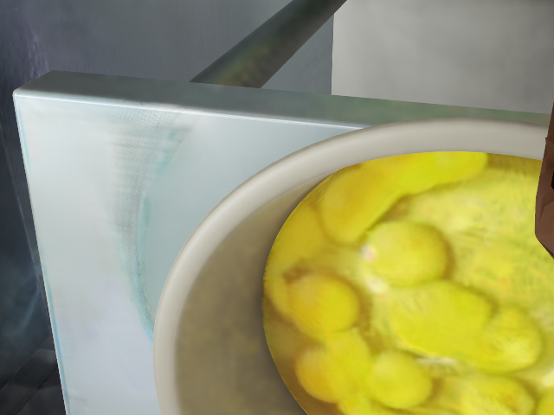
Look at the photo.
Where along the depth axis is the spot at pixel (397, 263), counting from the camera?
32.9 cm
Which is nearer to us in this shot, the spot at pixel (255, 343) or the spot at pixel (412, 45)?
The spot at pixel (255, 343)
Now find how far the spot at pixel (412, 45) is from the spot at pixel (397, 263).
62.4 cm
In this picture, how far from the camera is the spot at pixel (544, 257)?
31.4 cm
Report the depth value at the spot at pixel (512, 293).
32.6 cm
